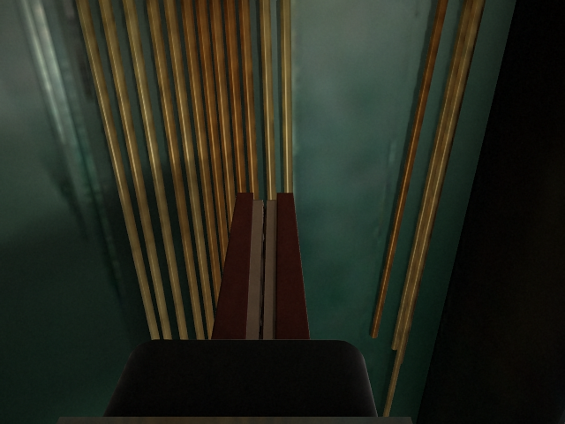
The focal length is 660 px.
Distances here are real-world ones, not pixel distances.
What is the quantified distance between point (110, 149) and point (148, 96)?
1.6 centimetres

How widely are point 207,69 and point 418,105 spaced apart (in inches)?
2.35

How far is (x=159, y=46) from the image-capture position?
0.142m

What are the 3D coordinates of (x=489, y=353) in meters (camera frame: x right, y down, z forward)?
(0.068, 0.047, 0.217)

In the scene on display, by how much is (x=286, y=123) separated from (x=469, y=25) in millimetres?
51

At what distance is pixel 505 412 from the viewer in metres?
0.215

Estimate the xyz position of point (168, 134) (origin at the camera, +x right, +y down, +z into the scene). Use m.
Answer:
(-0.027, -0.018, 0.157)

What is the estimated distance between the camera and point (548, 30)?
0.158 metres

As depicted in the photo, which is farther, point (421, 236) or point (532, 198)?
point (421, 236)

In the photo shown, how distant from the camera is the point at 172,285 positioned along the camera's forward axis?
18.9 centimetres

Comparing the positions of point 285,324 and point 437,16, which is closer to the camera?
point 285,324

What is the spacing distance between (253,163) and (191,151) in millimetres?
17

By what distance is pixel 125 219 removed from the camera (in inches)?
6.66

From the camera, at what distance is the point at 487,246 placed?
0.205 metres

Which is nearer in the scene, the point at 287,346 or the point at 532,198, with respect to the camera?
the point at 287,346

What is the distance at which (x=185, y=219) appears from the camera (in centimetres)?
17.5

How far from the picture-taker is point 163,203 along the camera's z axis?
16.9 cm
